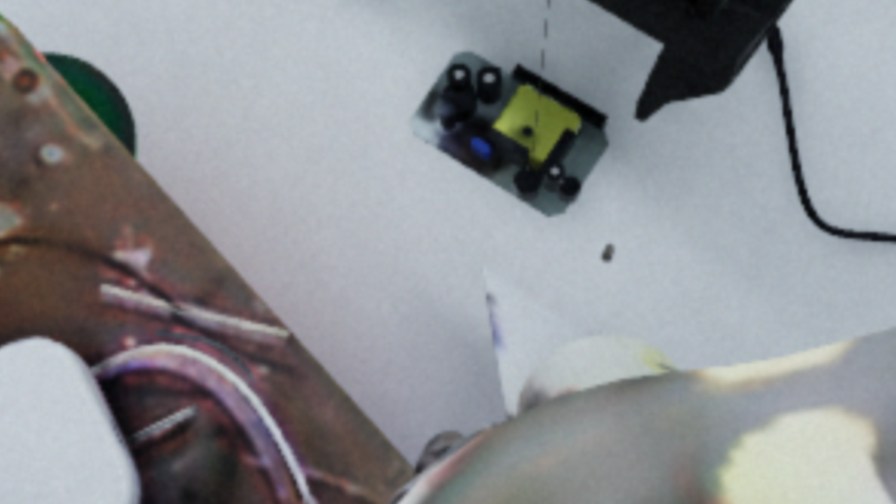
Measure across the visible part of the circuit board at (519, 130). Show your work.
Actual size ≈ 6.5 cm
Edges: (437, 80), (589, 173)
Size in pixels = √((589 − 437)² + (173 − 80)²) = 178 px
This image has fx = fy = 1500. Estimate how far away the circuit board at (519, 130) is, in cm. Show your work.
Distance = focal length × actual size ÷ size in pixels = 1500 × 6.5 ÷ 178 = 54.8 cm
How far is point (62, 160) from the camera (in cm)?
48.1
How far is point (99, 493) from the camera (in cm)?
43.0
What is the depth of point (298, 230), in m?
0.546
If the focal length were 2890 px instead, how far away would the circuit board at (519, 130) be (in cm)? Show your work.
Distance = focal length × actual size ÷ size in pixels = 2890 × 6.5 ÷ 178 = 105.5 cm
